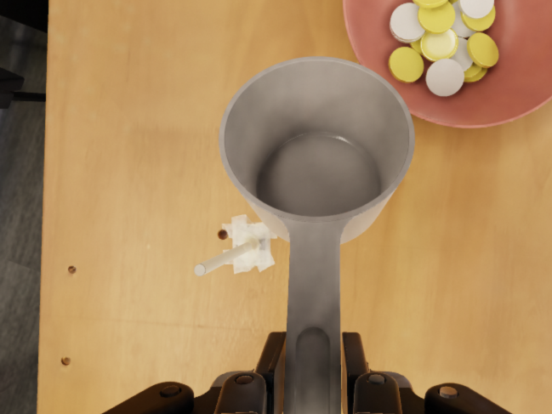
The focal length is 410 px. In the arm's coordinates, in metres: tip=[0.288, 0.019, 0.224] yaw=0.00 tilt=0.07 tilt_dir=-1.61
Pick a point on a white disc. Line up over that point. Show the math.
White disc: at (450, 70)
Going straight down, the gripper lands at: (321, 242)
Error right in the picture ~ 0.100 m
Error up in the picture ~ 0.139 m
Picture right, in the arm's axes = (cos(yaw), sin(yaw)) = (cos(0.00), sin(0.00)) = (1.000, 0.000)
Picture up, in the arm's axes = (-sin(yaw), cos(yaw)) = (0.000, 1.000)
Move = error right * picture right + error up * picture up = 0.100 * (1.000, 0.000) + 0.139 * (0.000, 1.000) = (0.100, 0.139) m
New position = tip + move = (0.288, 0.019) + (0.100, 0.139) = (0.388, 0.158) m
Length of the move = sqrt(0.100**2 + 0.139**2) = 0.171 m
Lined up to begin with (within 0.02 m)? 0.171 >= 0.02, so no
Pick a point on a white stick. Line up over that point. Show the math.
White stick: at (241, 250)
Going straight down, the gripper lands at: (321, 242)
Error right in the picture ~ -0.061 m
Error up in the picture ~ 0.001 m
Picture right, in the arm's axes = (cos(yaw), sin(yaw)) = (cos(0.00), sin(0.00)) = (1.000, 0.000)
Picture up, in the arm's axes = (-sin(yaw), cos(yaw)) = (0.000, 1.000)
Move = error right * picture right + error up * picture up = -0.061 * (1.000, 0.000) + 0.001 * (0.000, 1.000) = (-0.061, 0.001) m
New position = tip + move = (0.288, 0.019) + (-0.061, 0.001) = (0.227, 0.020) m
Length of the move = sqrt((-0.061)**2 + 0.001**2) = 0.061 m
Lined up to begin with (within 0.02 m)? 0.061 >= 0.02, so no
